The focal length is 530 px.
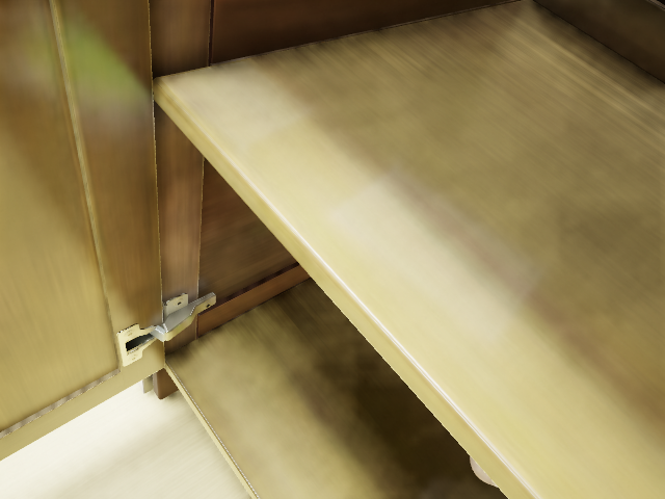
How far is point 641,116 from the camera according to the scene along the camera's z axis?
0.34 meters

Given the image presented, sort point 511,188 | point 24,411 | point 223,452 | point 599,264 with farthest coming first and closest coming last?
point 223,452 > point 24,411 > point 511,188 > point 599,264

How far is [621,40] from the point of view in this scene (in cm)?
38.6

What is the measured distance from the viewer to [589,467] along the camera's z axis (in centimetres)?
16.9

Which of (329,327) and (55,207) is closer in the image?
(55,207)

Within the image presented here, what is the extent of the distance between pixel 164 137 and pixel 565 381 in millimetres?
223

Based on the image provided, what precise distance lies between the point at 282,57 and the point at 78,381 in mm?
272

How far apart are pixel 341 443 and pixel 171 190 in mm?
251

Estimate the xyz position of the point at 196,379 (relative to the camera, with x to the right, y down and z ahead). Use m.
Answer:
(-0.114, 0.109, 0.442)

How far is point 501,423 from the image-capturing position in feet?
0.56

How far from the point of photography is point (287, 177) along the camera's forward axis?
0.734ft

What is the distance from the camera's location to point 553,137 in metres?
0.29

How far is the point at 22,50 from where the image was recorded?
7.81 inches

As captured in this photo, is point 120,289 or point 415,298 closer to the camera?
point 415,298

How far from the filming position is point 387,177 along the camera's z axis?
23.9cm

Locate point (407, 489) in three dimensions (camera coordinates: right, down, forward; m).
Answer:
(0.060, 0.192, 0.423)

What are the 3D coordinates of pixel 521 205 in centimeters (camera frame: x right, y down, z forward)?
(8.9, -2.1, 24.8)

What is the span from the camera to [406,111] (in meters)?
0.28

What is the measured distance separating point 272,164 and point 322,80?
0.08m

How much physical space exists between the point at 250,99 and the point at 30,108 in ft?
0.31

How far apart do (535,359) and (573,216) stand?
0.301 ft

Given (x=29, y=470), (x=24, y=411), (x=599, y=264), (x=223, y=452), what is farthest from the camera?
(x=29, y=470)
